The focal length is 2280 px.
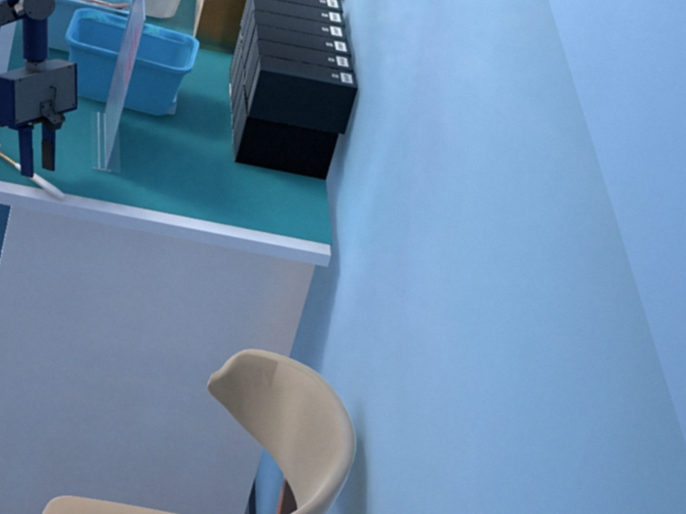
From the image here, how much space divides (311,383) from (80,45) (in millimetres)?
932

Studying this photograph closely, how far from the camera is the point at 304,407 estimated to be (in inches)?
140.61

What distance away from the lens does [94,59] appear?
4.178 meters

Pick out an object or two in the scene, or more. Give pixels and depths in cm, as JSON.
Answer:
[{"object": "black box", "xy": [332, 15], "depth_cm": 433.6}]

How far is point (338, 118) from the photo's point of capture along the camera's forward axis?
13.526 feet

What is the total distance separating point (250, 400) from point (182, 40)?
919 mm

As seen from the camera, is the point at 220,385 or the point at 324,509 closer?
the point at 324,509

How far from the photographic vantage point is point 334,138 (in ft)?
13.601

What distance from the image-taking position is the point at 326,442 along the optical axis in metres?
3.494

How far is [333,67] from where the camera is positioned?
4142mm

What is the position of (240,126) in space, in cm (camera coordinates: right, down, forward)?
(-18.6, -23.8, 415.8)

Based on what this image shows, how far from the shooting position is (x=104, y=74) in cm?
419.5

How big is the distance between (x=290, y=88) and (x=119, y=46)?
410 millimetres

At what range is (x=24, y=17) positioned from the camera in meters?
3.777

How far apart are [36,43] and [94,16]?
0.489m

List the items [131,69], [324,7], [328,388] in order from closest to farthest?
[328,388] → [131,69] → [324,7]

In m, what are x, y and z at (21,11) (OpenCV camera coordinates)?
(-0.526, -0.402, 3.727)
